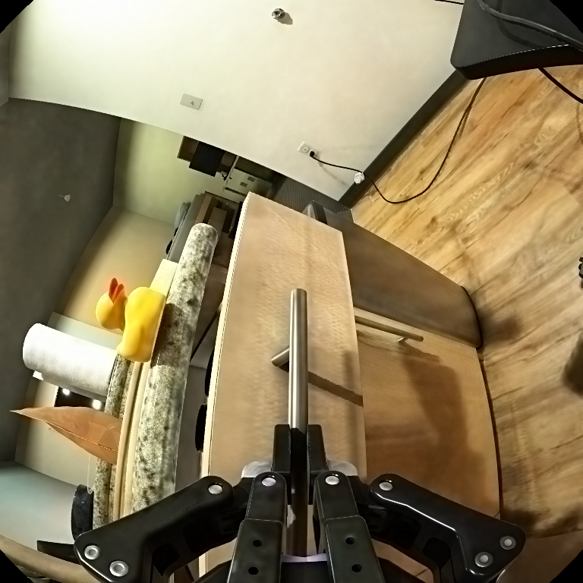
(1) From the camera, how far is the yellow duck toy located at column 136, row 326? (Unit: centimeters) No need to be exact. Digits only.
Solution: 20
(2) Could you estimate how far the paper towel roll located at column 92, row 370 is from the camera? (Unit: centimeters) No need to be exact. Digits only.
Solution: 53
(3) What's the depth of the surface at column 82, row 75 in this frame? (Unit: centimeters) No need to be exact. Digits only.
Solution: 80
